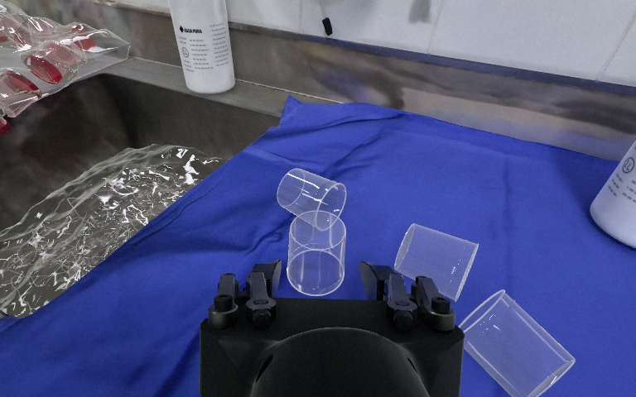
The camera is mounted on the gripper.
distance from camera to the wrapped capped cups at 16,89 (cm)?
49.6 cm.
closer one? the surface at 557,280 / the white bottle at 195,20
The surface at 557,280.
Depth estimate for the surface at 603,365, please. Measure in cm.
23.2 cm.
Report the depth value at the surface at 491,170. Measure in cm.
41.9 cm.
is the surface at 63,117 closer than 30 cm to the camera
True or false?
False.
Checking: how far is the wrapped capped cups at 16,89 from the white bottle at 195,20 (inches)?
11.5 in.
